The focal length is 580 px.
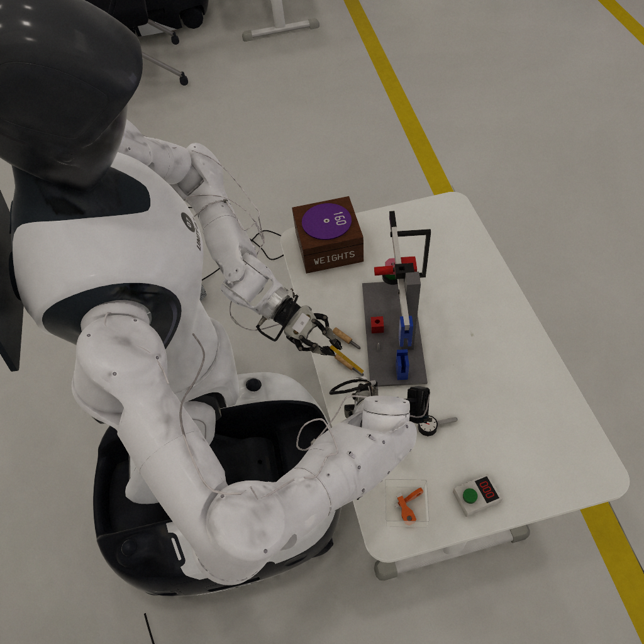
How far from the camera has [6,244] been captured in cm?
97.1

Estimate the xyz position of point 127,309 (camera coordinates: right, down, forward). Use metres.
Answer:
(-0.281, -0.019, 0.831)

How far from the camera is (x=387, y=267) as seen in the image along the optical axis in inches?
53.29

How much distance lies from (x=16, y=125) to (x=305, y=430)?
4.468ft

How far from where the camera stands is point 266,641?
5.676 feet

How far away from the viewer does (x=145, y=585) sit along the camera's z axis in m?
1.57

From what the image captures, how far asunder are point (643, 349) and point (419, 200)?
1113 mm

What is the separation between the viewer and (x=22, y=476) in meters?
2.11

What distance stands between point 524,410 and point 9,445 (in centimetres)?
187.7

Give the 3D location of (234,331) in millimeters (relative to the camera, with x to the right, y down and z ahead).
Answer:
(-367, 38, 2406)

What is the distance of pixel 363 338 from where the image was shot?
1.51 metres

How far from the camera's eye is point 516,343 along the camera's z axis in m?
1.47

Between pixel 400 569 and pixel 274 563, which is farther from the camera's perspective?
pixel 400 569

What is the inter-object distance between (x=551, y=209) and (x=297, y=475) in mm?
2278

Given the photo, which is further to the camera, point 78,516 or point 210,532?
point 78,516

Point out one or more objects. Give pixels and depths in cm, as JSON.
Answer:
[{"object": "case", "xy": [323, 255], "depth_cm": 160.3}, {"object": "timer", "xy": [473, 499], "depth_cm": 121.4}, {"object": "disc", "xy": [313, 217], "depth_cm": 162.8}, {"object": "rig", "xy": [402, 334], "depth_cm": 125.5}]

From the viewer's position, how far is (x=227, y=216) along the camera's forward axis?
4.161 ft

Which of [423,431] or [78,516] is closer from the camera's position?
[423,431]
